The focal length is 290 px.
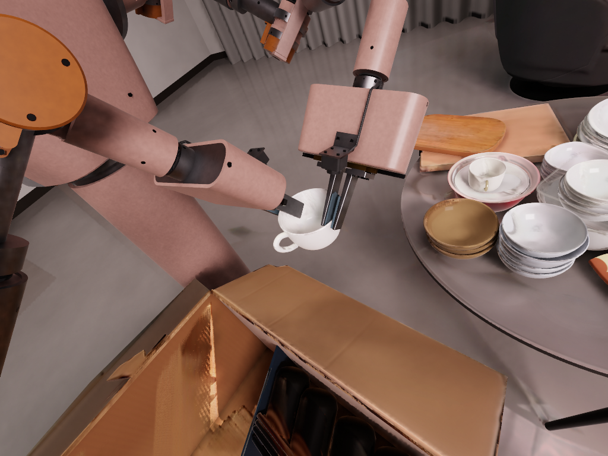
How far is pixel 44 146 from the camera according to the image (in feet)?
1.373

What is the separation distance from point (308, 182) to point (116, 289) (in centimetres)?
121.9

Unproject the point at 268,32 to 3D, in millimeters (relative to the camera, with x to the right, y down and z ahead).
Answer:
(-75, -409, 609)

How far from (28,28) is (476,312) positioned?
2.155 ft

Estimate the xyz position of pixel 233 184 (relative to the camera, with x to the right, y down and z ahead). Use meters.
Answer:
(-0.066, -0.040, 0.271)

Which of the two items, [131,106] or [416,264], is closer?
[131,106]

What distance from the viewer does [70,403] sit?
1191 millimetres

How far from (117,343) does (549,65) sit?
244.0cm

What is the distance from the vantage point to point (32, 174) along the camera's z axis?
45.8 centimetres

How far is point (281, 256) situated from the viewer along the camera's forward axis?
4.540 feet

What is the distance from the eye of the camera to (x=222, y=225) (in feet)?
5.518

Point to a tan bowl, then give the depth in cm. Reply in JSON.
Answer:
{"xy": [453, 221], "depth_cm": 62.2}

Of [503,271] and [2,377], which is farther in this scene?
[2,377]

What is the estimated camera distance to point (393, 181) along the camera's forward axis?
4.912 feet

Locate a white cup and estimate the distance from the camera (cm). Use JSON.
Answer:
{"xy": [485, 171], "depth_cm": 68.5}

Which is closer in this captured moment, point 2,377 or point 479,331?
point 479,331

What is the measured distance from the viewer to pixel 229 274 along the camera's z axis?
0.812 m

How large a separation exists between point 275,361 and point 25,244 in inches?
13.13

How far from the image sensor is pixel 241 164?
27.2cm
